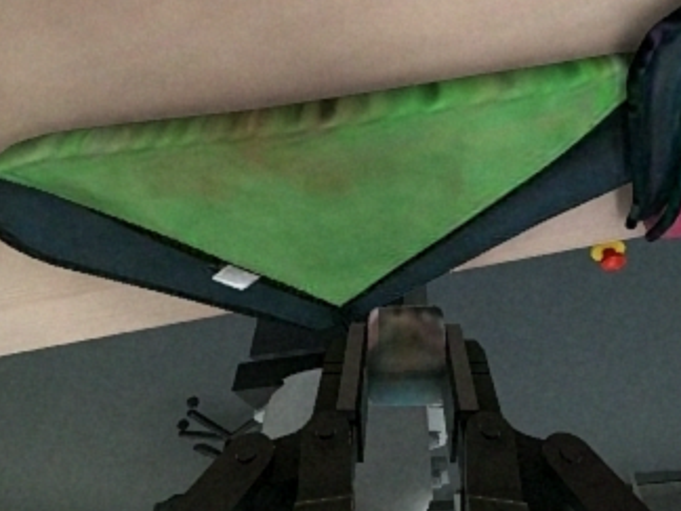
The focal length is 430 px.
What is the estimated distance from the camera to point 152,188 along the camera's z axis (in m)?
0.212

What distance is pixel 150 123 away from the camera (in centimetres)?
19.8

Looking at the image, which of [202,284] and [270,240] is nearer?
[270,240]

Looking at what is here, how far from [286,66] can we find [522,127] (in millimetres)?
102

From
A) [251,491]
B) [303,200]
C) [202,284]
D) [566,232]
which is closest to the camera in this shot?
[251,491]

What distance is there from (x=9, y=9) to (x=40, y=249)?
0.145 m

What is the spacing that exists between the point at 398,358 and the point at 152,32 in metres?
0.156

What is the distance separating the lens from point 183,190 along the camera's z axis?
0.695ft

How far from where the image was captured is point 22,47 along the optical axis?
0.599 feet

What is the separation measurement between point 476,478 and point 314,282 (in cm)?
18.3

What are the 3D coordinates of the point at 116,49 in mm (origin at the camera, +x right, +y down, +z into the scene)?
(-90, -86, 179)

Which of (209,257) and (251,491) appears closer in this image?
(251,491)

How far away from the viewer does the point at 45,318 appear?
0.361 m

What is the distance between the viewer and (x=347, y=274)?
0.867ft

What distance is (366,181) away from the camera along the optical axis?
0.657 ft

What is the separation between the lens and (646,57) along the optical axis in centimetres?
13.8

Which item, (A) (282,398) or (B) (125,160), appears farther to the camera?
(A) (282,398)

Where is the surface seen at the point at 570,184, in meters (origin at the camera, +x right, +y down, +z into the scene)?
(0.118, -0.037, 0.201)

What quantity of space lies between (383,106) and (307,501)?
13.4 centimetres

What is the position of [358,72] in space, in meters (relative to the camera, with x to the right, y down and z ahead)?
(0.008, -0.079, 0.175)

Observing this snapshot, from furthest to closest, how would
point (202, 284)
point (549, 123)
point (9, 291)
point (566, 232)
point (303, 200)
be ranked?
point (9, 291) > point (202, 284) > point (566, 232) > point (303, 200) > point (549, 123)

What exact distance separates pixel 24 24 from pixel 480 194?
204 mm

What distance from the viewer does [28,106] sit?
0.675 feet
